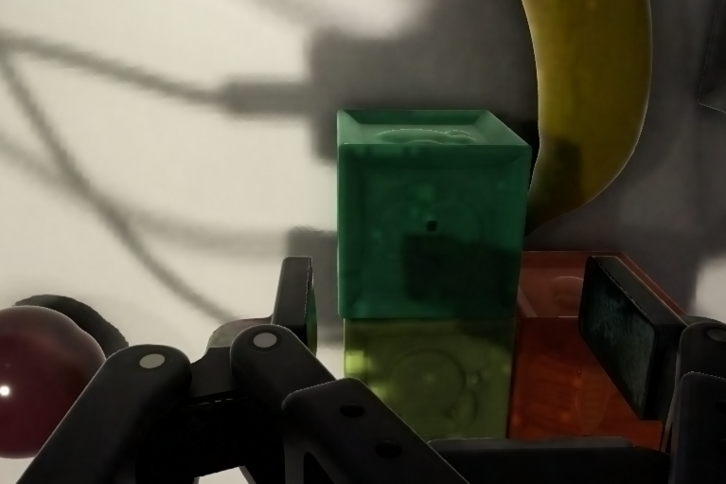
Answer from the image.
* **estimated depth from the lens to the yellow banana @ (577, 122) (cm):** 20.3
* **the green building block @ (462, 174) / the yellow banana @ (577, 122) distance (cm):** 4.5
